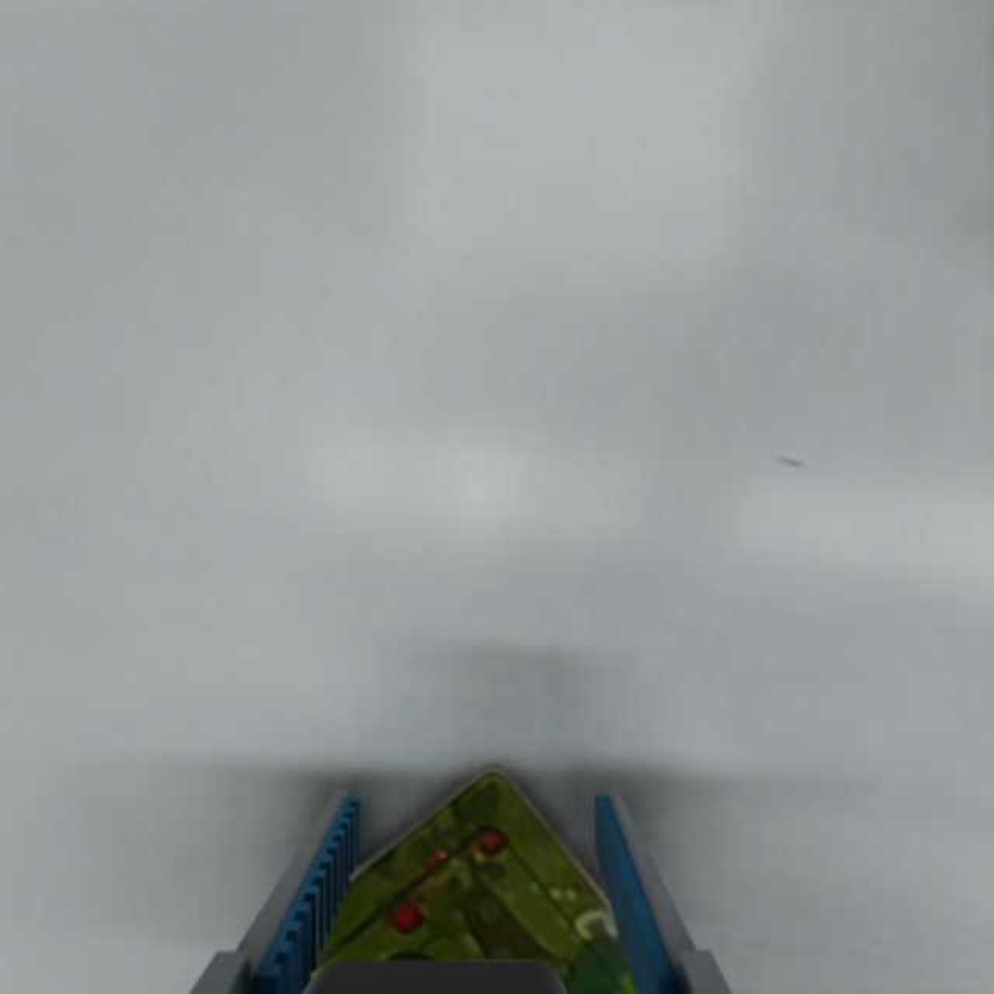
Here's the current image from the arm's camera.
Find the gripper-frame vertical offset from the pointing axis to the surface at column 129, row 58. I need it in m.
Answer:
up by 0.224 meters
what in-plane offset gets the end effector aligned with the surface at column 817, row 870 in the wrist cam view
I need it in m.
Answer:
right by 0.101 meters and down by 0.021 meters
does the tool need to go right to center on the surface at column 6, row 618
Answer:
no
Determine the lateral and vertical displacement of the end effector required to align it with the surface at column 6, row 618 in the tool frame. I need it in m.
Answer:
left by 0.141 meters and up by 0.054 meters
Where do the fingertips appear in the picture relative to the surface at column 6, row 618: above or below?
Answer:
below
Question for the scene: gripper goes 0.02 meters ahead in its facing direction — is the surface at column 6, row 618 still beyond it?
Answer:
no
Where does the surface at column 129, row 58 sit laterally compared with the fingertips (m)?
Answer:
left by 0.106 meters
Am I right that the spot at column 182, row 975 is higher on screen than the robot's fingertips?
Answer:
no
